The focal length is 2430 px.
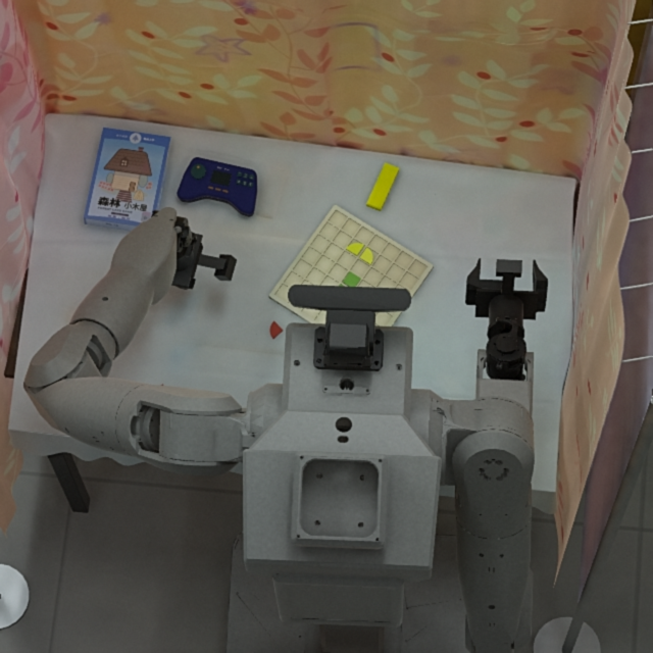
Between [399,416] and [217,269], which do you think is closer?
[399,416]

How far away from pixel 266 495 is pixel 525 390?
0.721 metres

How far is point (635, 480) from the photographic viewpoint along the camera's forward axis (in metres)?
3.736

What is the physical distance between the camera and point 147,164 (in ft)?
14.963

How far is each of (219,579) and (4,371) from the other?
84.6 centimetres

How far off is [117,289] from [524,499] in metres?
0.852

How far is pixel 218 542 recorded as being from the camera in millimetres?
5108

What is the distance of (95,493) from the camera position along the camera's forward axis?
5.148 m

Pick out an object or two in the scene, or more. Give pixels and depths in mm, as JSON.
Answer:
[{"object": "blue game controller", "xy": [221, 177], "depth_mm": 4534}, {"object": "yellow block", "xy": [392, 173], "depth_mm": 4563}, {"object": "blue box", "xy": [131, 157], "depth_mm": 4566}]

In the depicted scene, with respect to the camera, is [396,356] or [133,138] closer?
[396,356]

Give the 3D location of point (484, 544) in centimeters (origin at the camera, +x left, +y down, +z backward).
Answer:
(-23.6, 32.6, -363.9)

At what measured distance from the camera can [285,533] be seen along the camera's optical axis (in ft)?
10.995

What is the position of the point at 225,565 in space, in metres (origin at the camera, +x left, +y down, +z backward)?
(0.210, 0.501, -5.091)

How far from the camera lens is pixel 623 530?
5100mm

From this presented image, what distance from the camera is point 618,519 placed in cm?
396.2

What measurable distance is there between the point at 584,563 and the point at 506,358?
84.4cm

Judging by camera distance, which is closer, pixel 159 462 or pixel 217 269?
pixel 159 462

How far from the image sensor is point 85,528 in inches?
201.70
